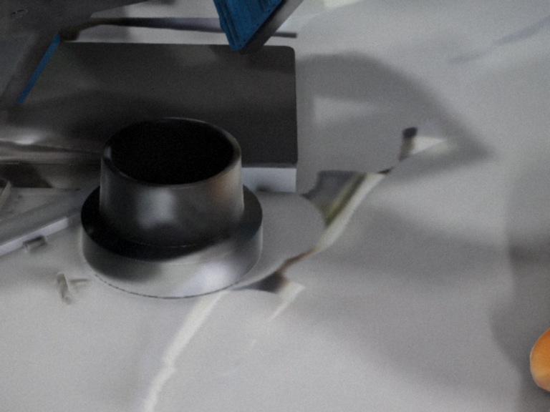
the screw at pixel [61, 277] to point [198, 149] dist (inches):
2
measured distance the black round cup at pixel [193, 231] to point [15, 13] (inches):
3
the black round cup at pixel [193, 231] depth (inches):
19
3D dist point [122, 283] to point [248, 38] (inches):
4
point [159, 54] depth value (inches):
23
